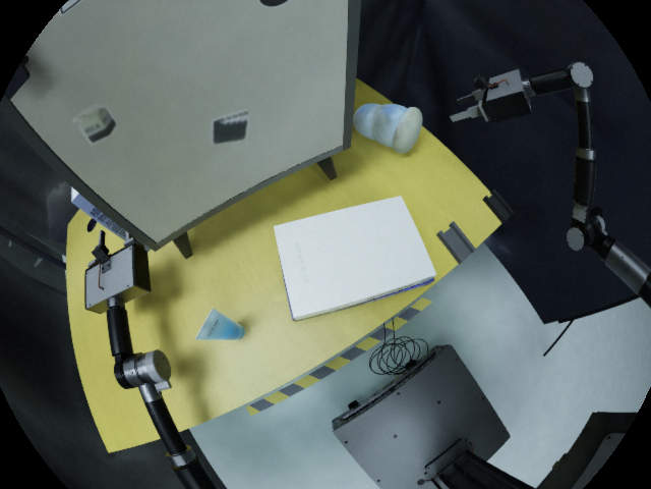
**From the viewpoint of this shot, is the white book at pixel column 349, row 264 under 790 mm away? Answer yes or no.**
yes

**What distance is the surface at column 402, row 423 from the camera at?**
approx. 632 mm

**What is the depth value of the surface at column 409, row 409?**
approx. 651 mm

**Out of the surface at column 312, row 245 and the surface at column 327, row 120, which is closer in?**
the surface at column 327, row 120

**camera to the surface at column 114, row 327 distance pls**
approx. 278 mm

